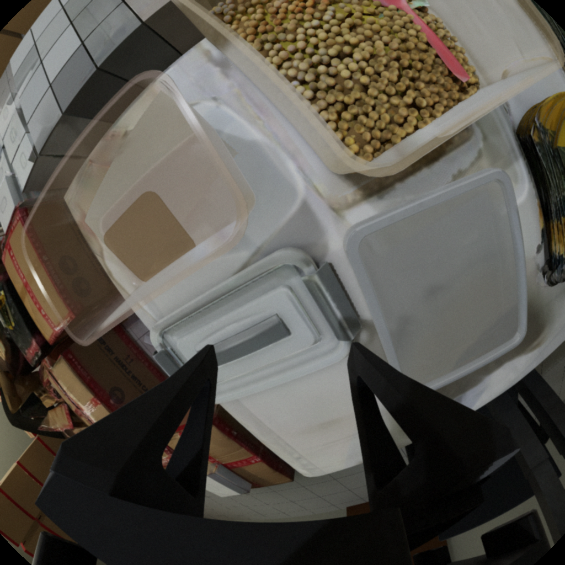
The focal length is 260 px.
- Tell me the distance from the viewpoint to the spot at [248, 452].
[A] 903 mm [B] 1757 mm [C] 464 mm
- A
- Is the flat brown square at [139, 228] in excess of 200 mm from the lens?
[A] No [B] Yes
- B
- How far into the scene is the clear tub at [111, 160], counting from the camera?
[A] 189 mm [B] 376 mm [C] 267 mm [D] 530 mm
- A
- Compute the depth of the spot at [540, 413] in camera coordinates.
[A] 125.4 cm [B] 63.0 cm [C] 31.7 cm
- C
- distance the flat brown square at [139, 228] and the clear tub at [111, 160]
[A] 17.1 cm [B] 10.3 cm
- B
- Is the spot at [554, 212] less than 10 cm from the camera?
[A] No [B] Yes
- A
